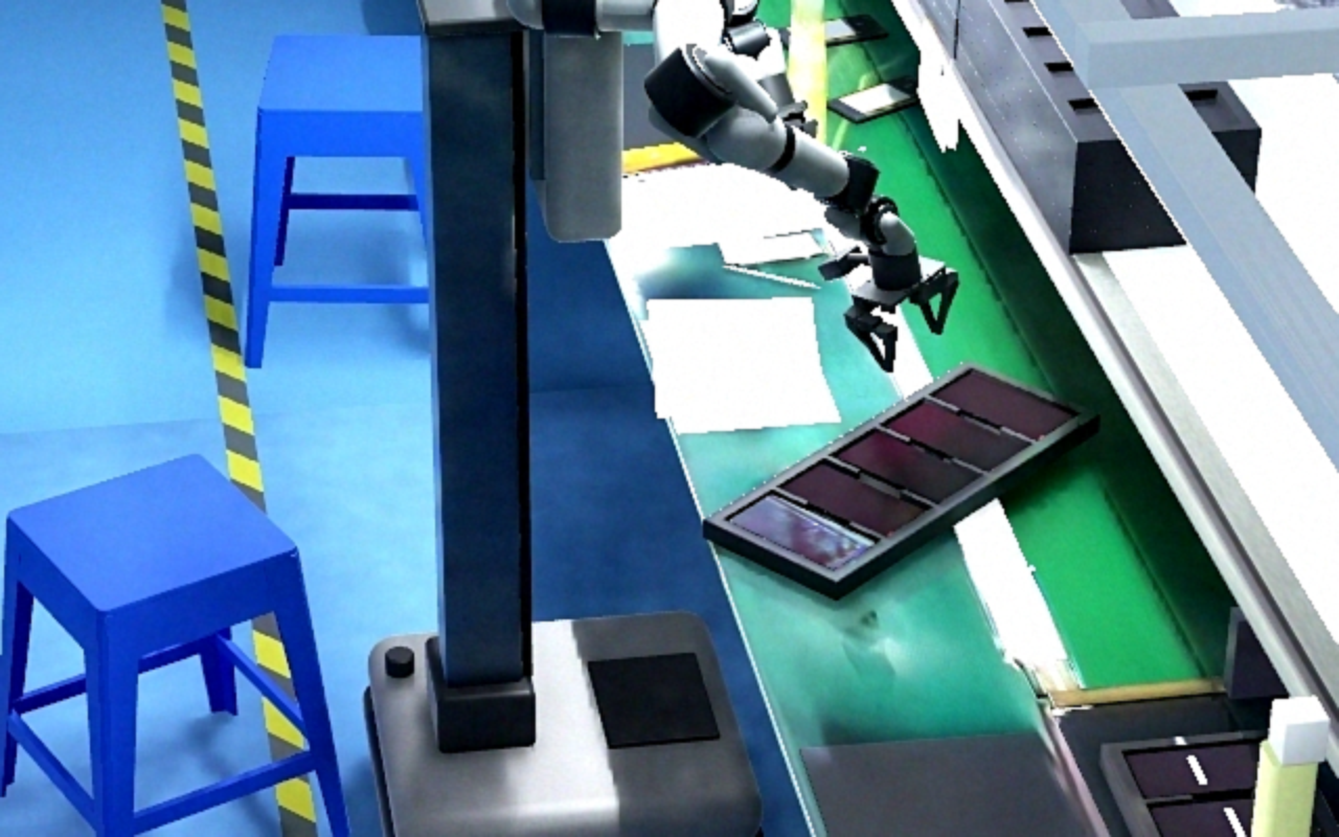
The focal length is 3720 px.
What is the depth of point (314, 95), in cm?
597.2
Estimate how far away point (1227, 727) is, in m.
3.990
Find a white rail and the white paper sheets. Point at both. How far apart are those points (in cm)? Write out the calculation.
White rail: at (994, 566), depth: about 425.4 cm
White paper sheets: at (718, 371), depth: about 464.1 cm
Gap in the image plane: about 38.5 cm
Depth gap = 464.1 - 425.4 = 38.7 cm
Straight-line distance = sqrt(gap in the image plane^2 + depth gap^2) = sqrt(38.5^2 + 38.7^2) = 54.6 cm
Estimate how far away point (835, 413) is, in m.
4.559
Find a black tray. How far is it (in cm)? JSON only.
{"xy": [898, 543], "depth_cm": 425.0}
